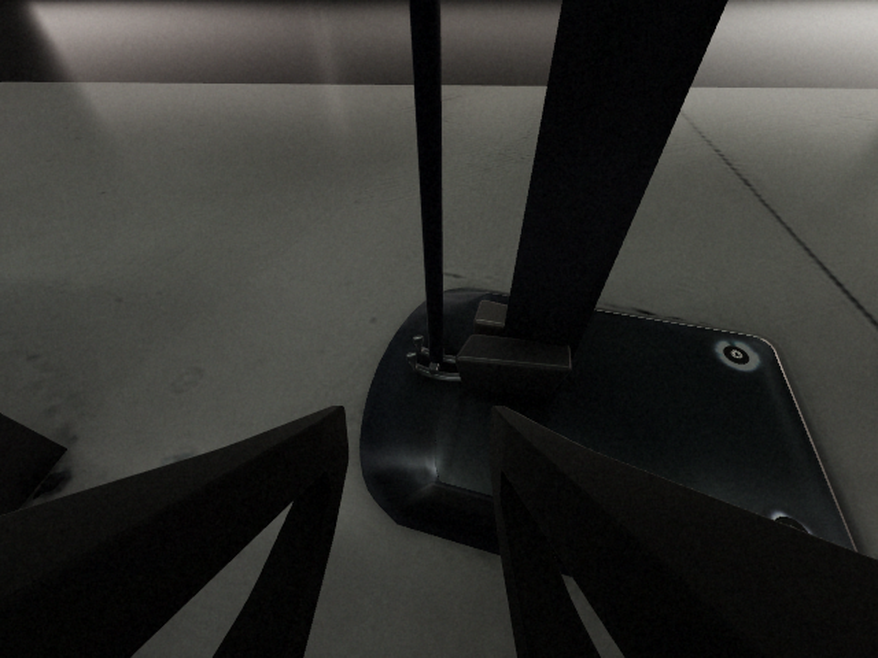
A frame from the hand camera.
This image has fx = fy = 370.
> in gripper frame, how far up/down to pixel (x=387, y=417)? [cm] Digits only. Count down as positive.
6.9
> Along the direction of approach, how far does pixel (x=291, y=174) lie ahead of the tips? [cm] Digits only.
38.4
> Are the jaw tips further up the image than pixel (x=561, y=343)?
no
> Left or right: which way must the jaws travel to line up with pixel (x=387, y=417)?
left
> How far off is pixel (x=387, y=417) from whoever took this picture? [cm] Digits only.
21.4
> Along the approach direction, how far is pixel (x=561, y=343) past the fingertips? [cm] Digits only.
9.6
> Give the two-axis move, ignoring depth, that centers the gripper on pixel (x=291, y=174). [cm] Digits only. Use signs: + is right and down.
-16.2, -7.3
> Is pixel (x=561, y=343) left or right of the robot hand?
right
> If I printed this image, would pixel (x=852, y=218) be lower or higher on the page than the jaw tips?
higher
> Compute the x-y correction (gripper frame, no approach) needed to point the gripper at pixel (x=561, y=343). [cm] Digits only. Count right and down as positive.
6.4, 1.7
